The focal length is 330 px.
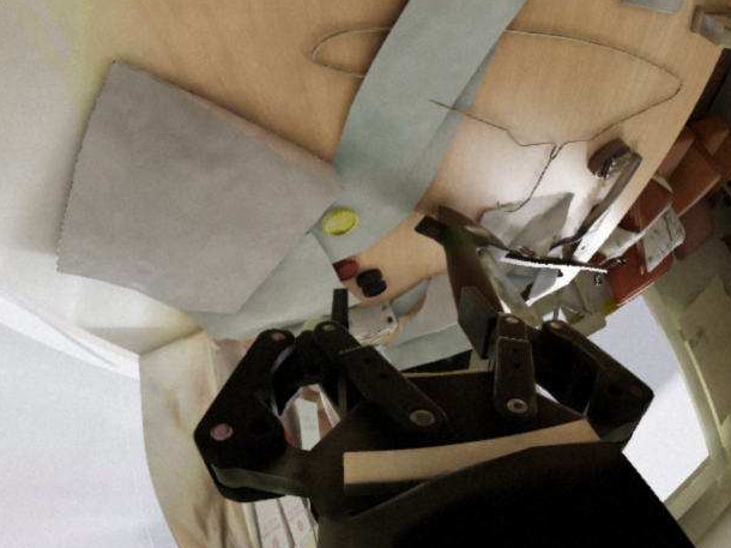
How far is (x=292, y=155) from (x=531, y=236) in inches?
14.57

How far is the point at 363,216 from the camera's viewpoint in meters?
0.285

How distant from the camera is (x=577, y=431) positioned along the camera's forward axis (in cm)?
6.4

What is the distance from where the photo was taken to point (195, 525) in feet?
0.870

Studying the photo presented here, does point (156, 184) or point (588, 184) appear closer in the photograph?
point (156, 184)

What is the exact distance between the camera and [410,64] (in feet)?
0.559

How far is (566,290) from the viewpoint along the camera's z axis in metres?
1.467

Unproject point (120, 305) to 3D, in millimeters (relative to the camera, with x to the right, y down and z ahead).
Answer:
(-241, 30, 264)

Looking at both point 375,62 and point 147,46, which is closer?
point 147,46

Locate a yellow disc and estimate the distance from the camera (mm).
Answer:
(334,220), 274 mm

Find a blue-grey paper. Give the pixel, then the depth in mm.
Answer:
[399,84], 183 mm

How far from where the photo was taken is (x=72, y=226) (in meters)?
0.156

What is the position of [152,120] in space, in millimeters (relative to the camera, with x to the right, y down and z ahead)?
(-114, -83, 140)

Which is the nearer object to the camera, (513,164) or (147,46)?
(147,46)

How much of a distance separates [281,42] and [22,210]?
0.677ft

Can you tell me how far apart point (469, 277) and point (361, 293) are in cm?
21.2

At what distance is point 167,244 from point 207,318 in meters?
0.143

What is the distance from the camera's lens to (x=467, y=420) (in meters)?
0.079

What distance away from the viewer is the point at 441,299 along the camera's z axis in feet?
1.484
